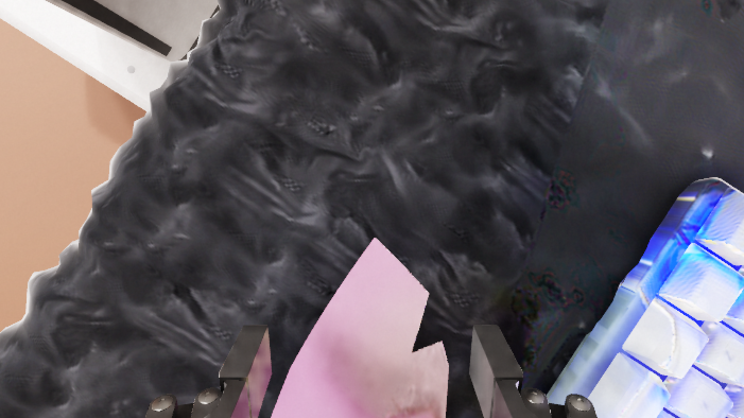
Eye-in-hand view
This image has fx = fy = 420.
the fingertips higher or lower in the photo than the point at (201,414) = Higher.
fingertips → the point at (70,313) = 11 cm.
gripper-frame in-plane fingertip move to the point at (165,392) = Left by 8 cm; down by 4 cm.
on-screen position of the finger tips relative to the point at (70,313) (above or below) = Below.
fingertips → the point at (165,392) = 9 cm.
